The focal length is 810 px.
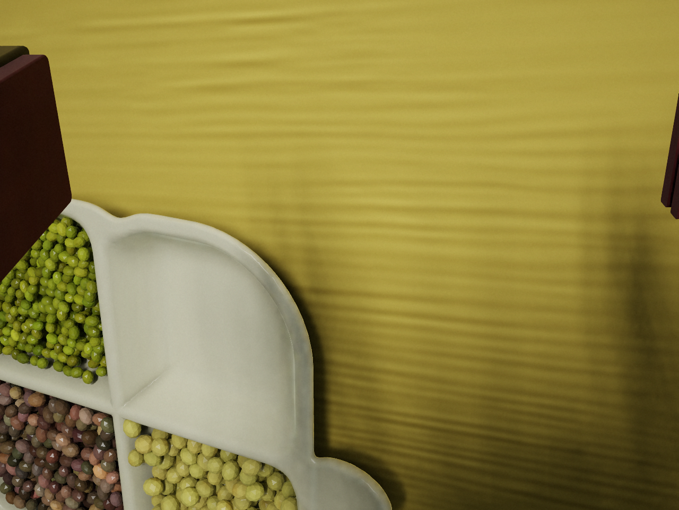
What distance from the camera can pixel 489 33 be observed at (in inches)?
8.00

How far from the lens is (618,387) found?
0.726ft

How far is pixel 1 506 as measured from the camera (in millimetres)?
342

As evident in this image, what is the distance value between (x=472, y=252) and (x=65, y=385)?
0.162 meters

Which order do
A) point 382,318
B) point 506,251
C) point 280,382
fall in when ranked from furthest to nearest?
point 280,382 > point 382,318 > point 506,251

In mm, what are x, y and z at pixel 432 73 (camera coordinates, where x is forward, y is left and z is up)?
(213, -24, 48)

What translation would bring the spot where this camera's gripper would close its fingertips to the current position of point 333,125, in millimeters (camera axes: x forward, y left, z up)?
(108, 5, 14)

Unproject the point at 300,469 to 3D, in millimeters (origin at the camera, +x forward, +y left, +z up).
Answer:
(257, 12, -68)

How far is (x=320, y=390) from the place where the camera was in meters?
0.268

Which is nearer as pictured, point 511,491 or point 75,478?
point 511,491

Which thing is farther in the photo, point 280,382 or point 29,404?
point 29,404

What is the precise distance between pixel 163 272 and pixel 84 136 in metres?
0.053

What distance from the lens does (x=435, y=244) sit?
230 mm

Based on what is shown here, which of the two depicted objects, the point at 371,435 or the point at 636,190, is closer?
the point at 636,190

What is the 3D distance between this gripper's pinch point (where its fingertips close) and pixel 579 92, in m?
0.095

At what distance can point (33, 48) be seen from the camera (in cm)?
27.0

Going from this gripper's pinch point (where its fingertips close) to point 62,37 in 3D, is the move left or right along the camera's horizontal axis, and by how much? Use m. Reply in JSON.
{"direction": "left", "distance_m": 0.093}

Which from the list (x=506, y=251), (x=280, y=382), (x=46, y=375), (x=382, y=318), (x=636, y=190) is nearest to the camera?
(x=636, y=190)

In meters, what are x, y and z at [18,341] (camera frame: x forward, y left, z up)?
(0.307, 0.122, -0.033)

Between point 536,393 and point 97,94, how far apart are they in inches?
6.57

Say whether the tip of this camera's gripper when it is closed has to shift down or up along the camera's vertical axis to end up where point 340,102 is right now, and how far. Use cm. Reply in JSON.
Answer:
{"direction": "up", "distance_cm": 2.0}

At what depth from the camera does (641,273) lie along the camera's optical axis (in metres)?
0.208

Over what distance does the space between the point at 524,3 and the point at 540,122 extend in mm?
29

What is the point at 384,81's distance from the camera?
0.721ft

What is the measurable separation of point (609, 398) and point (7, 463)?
24.3 centimetres

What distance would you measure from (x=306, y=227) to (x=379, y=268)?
0.085 feet

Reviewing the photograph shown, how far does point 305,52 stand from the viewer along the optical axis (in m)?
0.227
